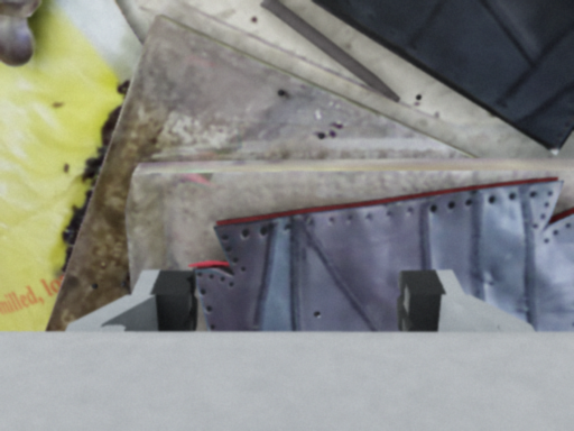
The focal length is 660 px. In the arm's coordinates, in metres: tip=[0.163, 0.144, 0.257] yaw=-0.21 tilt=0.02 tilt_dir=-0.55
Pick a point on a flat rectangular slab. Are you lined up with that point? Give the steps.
Flat rectangular slab: pixel (252, 95)
Where the gripper would land: (285, 130)
Gap right in the image ≈ -0.017 m
Gap up in the image ≈ 0.019 m
Image right, in the arm's axes = (cos(yaw), sin(yaw)) = (cos(-0.21), sin(-0.21)) = (0.978, -0.208)
Image up, in the arm's axes = (-sin(yaw), cos(yaw)) = (0.208, 0.978)
Move = gap right × image right + gap up × image up = -0.017 × (0.978, -0.208) + 0.019 × (0.208, 0.978) = (-0.013, 0.022) m
New position = tip + move = (0.163, 0.144) + (-0.013, 0.022) = (0.150, 0.166) m
Distance to move = √((-0.013)² + 0.022²) = 0.026 m
Lined up (within 0.02 m)? 0.026 ≥ 0.02, so no
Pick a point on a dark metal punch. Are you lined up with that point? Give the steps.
Dark metal punch: pixel (378, 85)
Where the gripper would land: (285, 130)
Gap right in the image ≈ 0.050 m
Gap up in the image ≈ 0.022 m
Image right, in the arm's axes = (cos(yaw), sin(yaw)) = (cos(-0.21), sin(-0.21)) = (0.978, -0.208)
Image up, in the arm's axes = (-sin(yaw), cos(yaw)) = (0.208, 0.978)
Move = gap right × image right + gap up × image up = 0.050 × (0.978, -0.208) + 0.022 × (0.208, 0.978) = (0.053, 0.011) m
New position = tip + move = (0.163, 0.144) + (0.053, 0.011) = (0.216, 0.155) m
Distance to move = √(0.053² + 0.011²) = 0.054 m
Lined up (within 0.02 m)? 0.054 ≥ 0.02, so no
